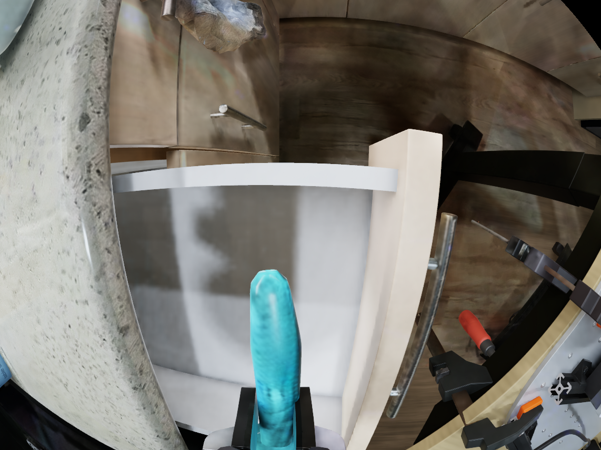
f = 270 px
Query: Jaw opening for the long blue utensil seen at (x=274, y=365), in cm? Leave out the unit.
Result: 1.9
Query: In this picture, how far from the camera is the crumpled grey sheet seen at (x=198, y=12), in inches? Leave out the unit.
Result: 6.9
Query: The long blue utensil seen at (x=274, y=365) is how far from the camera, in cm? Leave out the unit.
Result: 9.5
